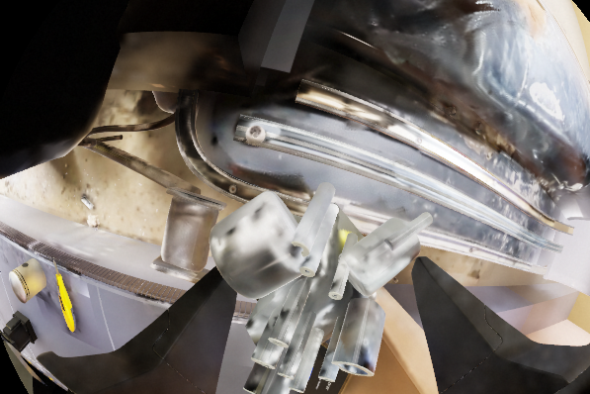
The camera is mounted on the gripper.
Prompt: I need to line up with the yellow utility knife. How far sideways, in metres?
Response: Left 0.411 m.

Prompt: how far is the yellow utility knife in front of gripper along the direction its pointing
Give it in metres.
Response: 0.039 m.

